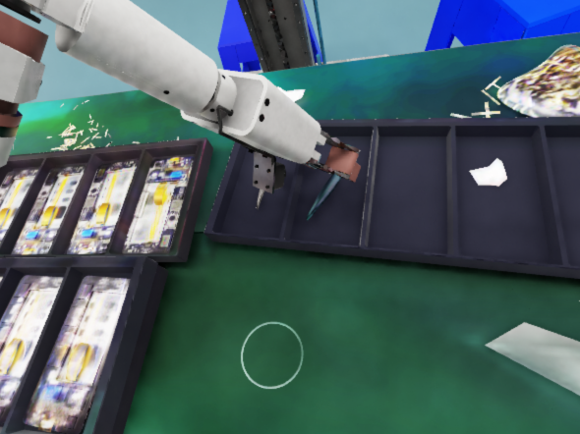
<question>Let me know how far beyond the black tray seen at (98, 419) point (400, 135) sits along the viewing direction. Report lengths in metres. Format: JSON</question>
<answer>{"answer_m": 0.116}</answer>
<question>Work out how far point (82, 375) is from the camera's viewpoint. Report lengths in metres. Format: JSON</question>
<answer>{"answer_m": 0.344}</answer>
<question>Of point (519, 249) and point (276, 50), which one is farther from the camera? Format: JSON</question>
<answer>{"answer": "point (276, 50)"}</answer>
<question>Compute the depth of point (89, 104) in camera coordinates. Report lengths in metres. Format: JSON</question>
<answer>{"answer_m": 0.643}</answer>
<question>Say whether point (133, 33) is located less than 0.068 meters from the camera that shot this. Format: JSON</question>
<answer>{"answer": false}</answer>
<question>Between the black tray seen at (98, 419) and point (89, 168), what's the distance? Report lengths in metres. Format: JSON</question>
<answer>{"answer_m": 0.367}</answer>
